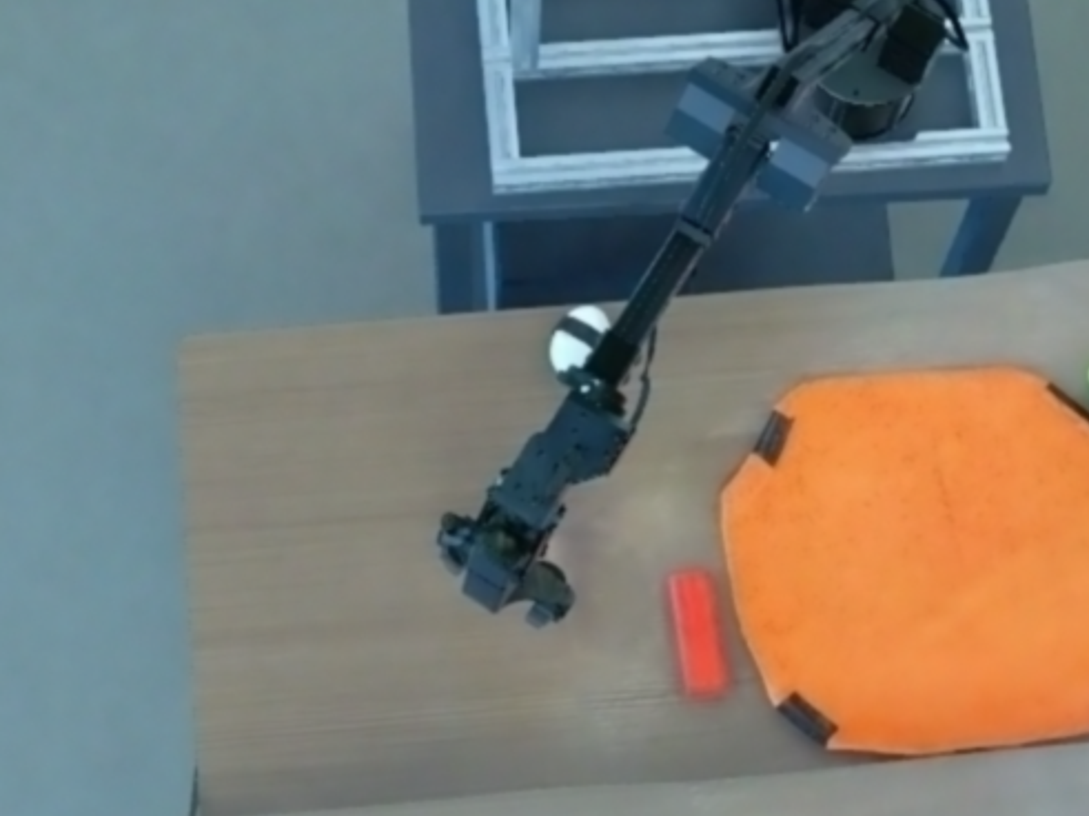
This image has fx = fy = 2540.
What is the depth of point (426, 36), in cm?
190.8
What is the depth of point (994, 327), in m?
1.858
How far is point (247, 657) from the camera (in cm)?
177.4
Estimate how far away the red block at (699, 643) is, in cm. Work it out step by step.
Physical span ~ 8.9 cm
Endpoints: (688, 572), (708, 696)
Span in the image = sqrt((708 - 688)**2 + (696 - 572)**2) = 126 px
Depth = focal length * physical span / span in the image = 2540 * 8.9 / 126 = 179.4 cm
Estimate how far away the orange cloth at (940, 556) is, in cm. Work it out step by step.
Physical span ~ 27.9 cm
Endpoints: (921, 372), (960, 749)
Span in the image = sqrt((960 - 921)**2 + (749 - 372)**2) = 379 px
Depth = focal length * physical span / span in the image = 2540 * 27.9 / 379 = 187.0 cm
